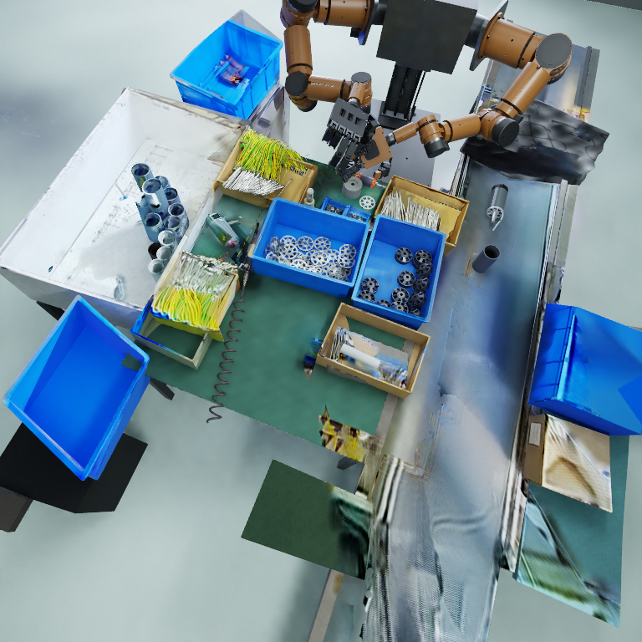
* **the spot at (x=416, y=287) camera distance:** 5.8 feet.
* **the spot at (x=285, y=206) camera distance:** 5.8 feet.
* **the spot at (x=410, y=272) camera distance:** 6.0 feet.
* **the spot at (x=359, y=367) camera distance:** 5.3 feet.
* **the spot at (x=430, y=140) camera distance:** 5.4 feet.
